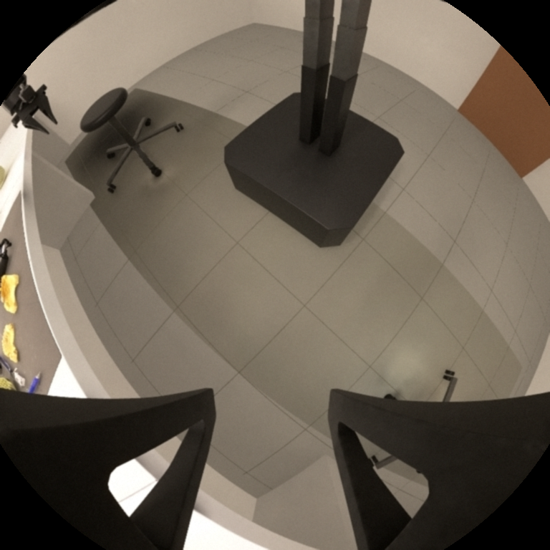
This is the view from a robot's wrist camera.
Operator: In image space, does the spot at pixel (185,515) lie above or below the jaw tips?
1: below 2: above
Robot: 1: below
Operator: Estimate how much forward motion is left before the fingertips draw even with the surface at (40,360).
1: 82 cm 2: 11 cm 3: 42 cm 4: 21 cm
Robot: 2: 11 cm
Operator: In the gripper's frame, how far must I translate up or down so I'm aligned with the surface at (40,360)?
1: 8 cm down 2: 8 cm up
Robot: 1: 8 cm down
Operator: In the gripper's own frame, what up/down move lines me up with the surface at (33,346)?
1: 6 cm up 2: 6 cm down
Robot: 2: 6 cm down
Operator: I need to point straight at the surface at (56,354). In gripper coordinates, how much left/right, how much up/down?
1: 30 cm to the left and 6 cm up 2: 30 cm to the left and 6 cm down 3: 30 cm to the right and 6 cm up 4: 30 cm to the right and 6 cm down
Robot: 2: 30 cm to the left and 6 cm down
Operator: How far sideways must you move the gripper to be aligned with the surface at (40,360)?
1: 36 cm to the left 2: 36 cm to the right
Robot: 1: 36 cm to the left
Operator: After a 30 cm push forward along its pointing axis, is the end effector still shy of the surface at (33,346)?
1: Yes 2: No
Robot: 2: No
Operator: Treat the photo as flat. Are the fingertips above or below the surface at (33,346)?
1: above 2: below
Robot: 2: below
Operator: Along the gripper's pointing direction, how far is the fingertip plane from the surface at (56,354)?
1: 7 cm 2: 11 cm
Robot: 2: 11 cm
